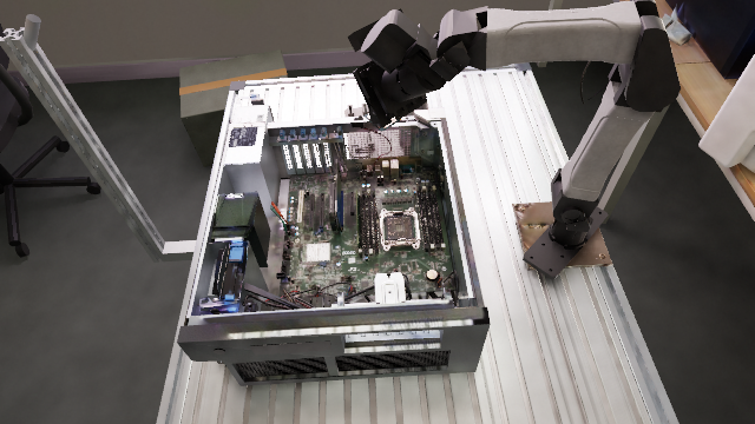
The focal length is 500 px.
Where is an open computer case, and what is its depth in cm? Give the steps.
Location: (389, 291)
Edges: (204, 236), (474, 256)
Apparent span = √((474 - 204)² + (256 - 236)²) = 271 px
Physical span ≈ 42.7 cm
Depth = focal length × physical span / apparent span = 500 × 42.7 / 271 = 78.8 cm
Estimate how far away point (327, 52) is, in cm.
261.8
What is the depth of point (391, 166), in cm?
104.4
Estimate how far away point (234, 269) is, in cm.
76.0
